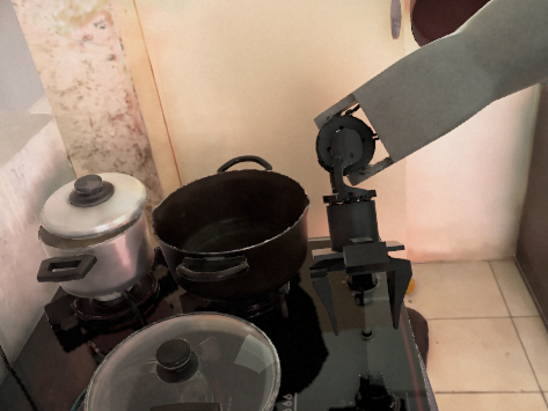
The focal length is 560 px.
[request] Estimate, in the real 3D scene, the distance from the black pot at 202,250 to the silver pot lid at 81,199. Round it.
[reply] A string stretched from the black pot at 202,250 to the silver pot lid at 81,199 would measure 0.21m.
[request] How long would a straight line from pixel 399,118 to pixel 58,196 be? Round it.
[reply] The direct distance between pixel 399,118 and pixel 58,196 works out to 0.55m.
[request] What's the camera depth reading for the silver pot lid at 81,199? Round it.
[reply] Looking through the camera, the silver pot lid at 81,199 is about 0.83m away.
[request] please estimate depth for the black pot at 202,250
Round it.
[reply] The black pot at 202,250 is at a depth of 0.91m.
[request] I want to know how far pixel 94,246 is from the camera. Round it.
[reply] The depth at pixel 94,246 is 0.78m.
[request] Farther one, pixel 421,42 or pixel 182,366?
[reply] Between pixel 182,366 and pixel 421,42, the one that lies farther from the camera is pixel 421,42.
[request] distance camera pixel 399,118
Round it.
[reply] The estimated depth of pixel 399,118 from the camera is 0.60m.
